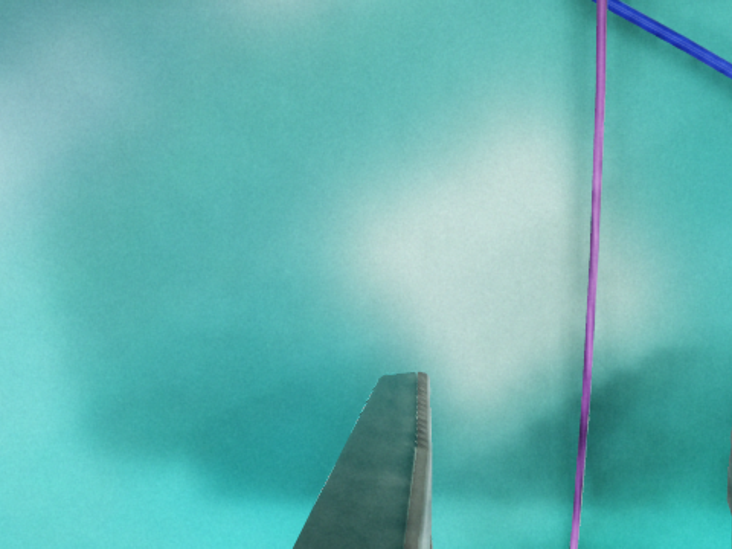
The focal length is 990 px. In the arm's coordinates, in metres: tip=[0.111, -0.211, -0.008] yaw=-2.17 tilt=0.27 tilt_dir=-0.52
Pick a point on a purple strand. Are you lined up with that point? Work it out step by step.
Purple strand: pixel (590, 299)
Spot straight below the gripper: (568, 350)
Gap right in the image ~ 0.002 m
Gap up in the image ~ 0.008 m
Image right, in the arm's axes = (cos(yaw), sin(yaw)) = (cos(-2.17), sin(-2.17)) = (-0.564, -0.826)
Image up, in the arm's axes = (-sin(yaw), cos(yaw)) = (0.826, -0.564)
Move = gap right * image right + gap up * image up = 0.002 * (-0.564, -0.826) + 0.008 * (0.826, -0.564) = (0.005, -0.006) m
New position = tip + move = (0.111, -0.211) + (0.005, -0.006) = (0.116, -0.217) m
Distance to move = sqrt(0.005**2 + (-0.006)**2) = 0.008 m
Lined up (within 0.02 m)? 0.008 < 0.02, so yes
